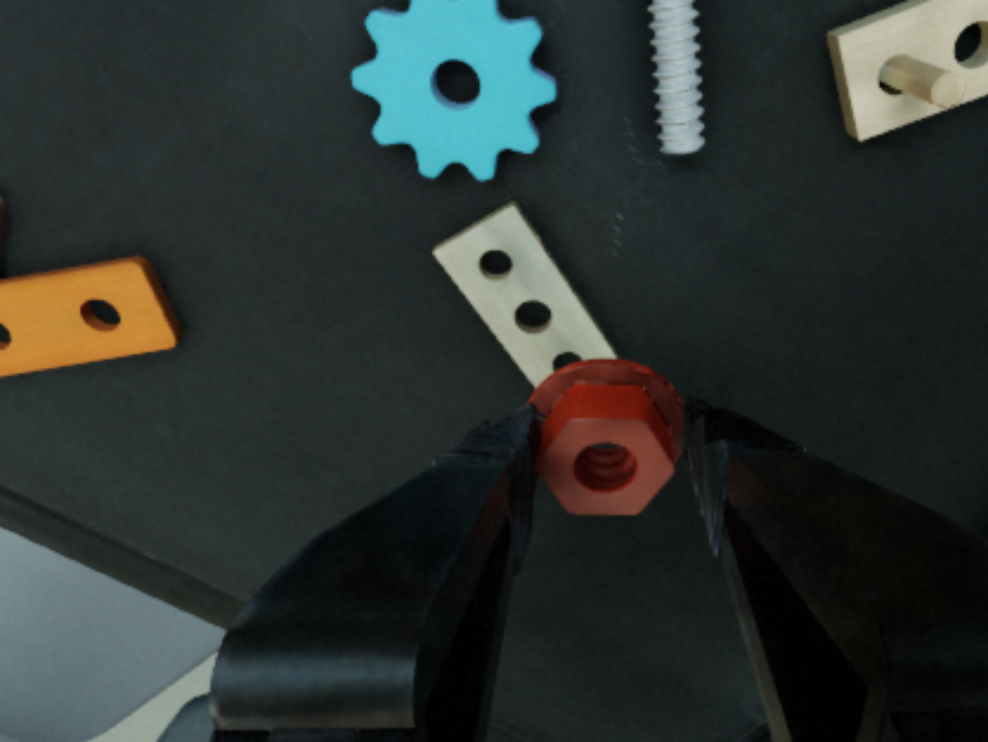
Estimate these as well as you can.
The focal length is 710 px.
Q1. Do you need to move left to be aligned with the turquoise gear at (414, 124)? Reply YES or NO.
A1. YES

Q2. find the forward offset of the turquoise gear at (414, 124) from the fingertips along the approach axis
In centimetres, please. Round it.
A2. About 8 cm

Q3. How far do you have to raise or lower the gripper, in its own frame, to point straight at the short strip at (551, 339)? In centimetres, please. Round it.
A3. Down: 3 cm

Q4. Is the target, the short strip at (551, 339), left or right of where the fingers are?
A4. Left

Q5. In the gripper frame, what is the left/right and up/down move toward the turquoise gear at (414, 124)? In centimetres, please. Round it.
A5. Left: 5 cm, up: 4 cm

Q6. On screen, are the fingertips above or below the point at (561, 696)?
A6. Above

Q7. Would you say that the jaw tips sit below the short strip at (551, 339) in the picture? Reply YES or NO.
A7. YES

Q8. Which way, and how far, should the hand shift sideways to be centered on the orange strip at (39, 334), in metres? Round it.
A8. Left: 0.18 m

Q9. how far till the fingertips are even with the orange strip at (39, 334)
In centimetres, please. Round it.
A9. About 8 cm

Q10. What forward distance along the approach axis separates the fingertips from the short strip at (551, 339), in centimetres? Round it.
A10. About 8 cm

